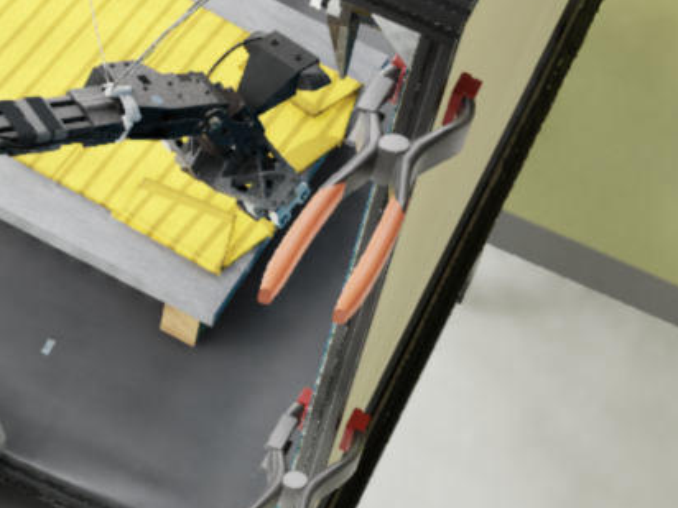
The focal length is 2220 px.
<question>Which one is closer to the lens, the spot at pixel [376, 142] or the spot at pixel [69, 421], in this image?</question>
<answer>The spot at pixel [376, 142]</answer>
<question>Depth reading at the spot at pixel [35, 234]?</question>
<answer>7.3 feet</answer>
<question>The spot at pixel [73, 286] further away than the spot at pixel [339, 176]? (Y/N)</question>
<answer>Y</answer>
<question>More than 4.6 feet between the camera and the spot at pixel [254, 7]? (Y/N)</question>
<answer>Y</answer>
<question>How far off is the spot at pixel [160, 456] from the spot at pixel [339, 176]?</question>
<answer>3.4 feet</answer>
